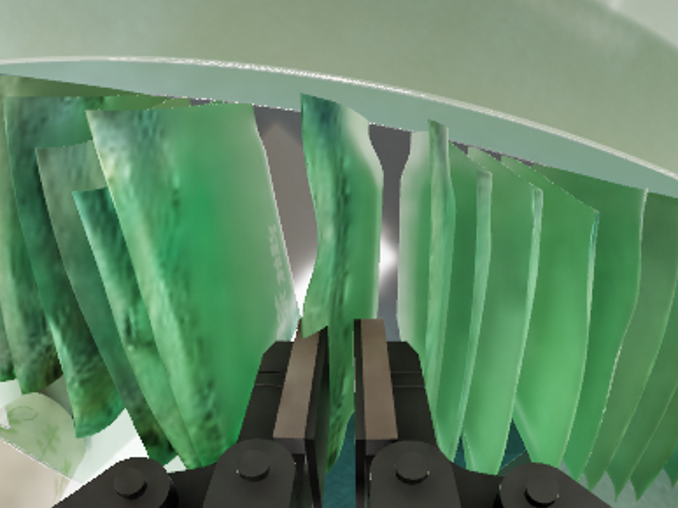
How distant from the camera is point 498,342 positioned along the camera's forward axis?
0.102 m

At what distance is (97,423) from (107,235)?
0.055 meters

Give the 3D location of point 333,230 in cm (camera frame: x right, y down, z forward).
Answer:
(-0.1, -0.5, 8.6)

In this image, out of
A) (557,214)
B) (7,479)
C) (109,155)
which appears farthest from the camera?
(7,479)

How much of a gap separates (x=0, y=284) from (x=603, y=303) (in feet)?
0.512

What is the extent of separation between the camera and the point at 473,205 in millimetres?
98

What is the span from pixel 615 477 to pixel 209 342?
0.129 meters

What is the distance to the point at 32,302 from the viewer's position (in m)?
0.096

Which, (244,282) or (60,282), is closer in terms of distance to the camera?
(60,282)

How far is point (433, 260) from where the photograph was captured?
0.268 ft

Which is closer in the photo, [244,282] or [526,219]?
[526,219]

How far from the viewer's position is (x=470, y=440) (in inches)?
4.45

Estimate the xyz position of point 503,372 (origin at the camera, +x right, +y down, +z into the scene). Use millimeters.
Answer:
(41, 29, 99)

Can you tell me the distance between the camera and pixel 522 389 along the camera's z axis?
4.78 inches

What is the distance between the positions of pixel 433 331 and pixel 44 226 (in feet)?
0.307

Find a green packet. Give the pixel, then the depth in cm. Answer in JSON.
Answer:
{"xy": [344, 249], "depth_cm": 9.1}

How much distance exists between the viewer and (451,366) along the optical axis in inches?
4.15

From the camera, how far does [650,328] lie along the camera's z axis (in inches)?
3.56
